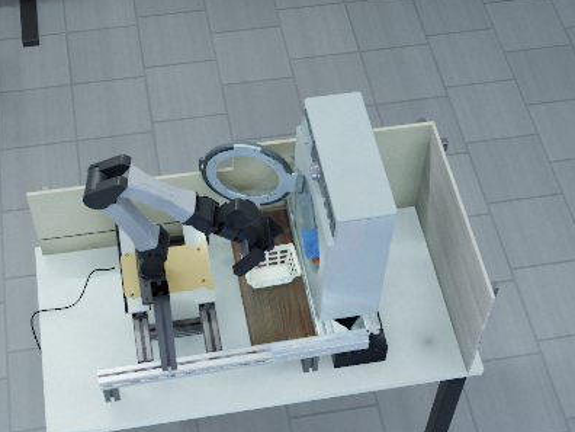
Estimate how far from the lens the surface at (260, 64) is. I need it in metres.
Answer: About 4.58 metres.
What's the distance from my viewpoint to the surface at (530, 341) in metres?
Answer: About 3.84 metres.
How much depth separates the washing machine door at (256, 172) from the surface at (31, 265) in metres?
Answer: About 1.12 metres.
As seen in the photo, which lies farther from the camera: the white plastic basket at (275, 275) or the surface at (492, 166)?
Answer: The surface at (492, 166).
